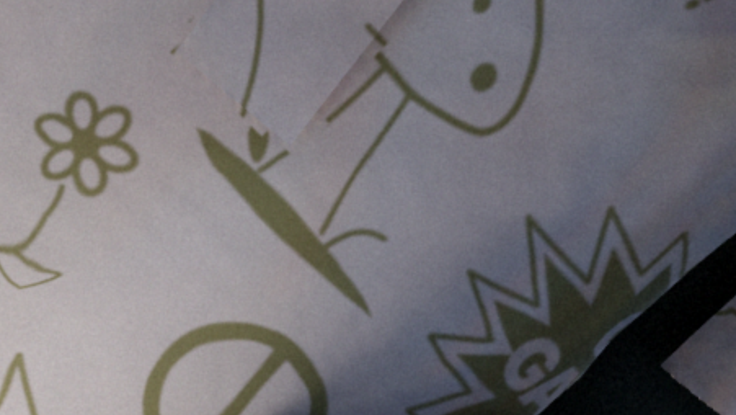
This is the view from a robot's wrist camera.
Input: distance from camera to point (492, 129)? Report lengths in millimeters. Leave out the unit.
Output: 86
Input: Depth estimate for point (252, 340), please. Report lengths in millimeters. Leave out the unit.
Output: 97
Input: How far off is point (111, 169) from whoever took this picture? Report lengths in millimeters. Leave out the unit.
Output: 92
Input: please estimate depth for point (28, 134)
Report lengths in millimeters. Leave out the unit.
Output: 91
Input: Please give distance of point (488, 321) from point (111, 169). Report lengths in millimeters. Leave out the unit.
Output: 58
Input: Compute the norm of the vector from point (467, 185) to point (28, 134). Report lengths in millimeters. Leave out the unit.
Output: 62
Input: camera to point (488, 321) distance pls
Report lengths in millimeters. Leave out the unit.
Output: 92
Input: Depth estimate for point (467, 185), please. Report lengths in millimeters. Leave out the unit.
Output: 88
